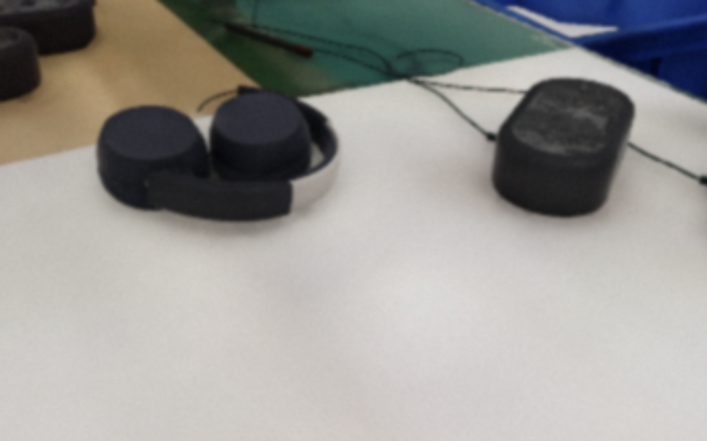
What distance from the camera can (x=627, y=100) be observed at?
1.835 feet

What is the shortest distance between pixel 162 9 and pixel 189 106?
32.1cm

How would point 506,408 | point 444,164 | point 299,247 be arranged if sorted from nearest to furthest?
point 506,408, point 299,247, point 444,164

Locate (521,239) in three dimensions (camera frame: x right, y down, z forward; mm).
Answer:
(113, 11, 473)

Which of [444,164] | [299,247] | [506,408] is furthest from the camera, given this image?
[444,164]

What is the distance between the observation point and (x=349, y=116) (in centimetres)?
62.7

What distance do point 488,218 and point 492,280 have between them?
70 mm

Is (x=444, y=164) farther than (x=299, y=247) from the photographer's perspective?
Yes

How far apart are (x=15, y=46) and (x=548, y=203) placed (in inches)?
18.67

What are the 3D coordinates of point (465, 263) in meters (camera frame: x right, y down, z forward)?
(0.071, 0.026, 0.449)

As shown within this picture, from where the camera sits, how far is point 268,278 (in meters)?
0.432

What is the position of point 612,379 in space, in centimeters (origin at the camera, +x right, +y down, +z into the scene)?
(13.3, 8.0, 36.9)

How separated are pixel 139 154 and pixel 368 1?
0.578 metres

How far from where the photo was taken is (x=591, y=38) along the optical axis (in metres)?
0.893

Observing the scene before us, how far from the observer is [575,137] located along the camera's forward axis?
1.675 ft

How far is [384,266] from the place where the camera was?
0.445 metres

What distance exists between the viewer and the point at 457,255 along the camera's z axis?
1.496 ft

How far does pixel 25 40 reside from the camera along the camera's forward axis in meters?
0.639

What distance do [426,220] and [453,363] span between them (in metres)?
0.136

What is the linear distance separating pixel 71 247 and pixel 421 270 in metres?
0.219

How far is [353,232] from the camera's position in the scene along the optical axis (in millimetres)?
475

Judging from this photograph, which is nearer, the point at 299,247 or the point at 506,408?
the point at 506,408

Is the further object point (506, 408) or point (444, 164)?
point (444, 164)
